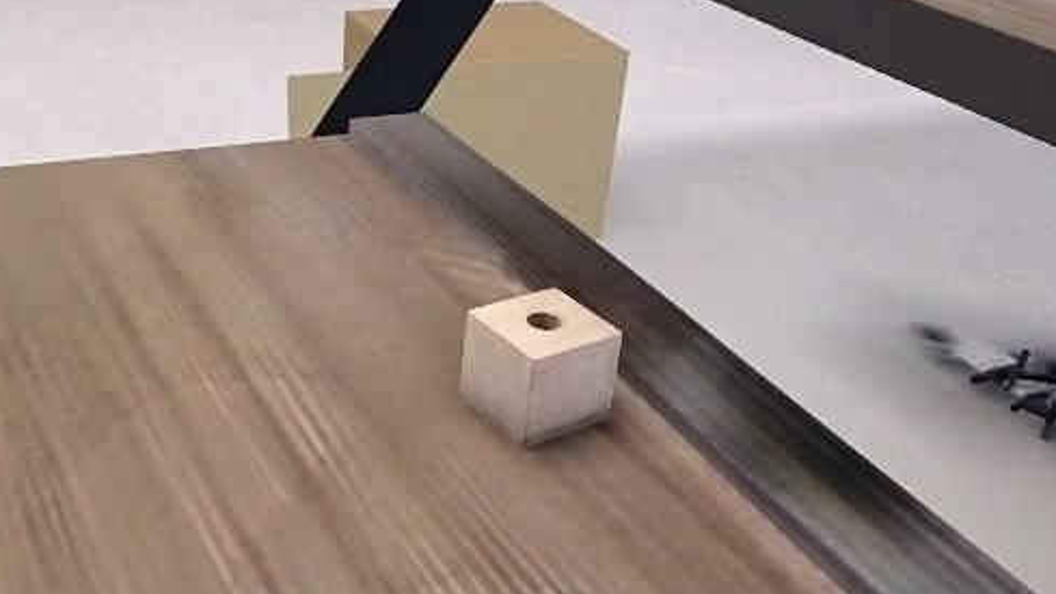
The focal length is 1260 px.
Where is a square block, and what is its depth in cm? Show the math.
Location: (545, 387)
Edge pixels: (462, 358), (615, 375)
Apparent size = √((615 - 462)² + (375 - 358)²) = 154 px
True size ≈ 4.1 cm
Distance from the camera = focal length × true size / apparent size = 1260 × 4.1 / 154 = 33.5 cm
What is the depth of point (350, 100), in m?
0.54
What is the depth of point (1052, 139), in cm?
20.1
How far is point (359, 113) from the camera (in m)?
0.54
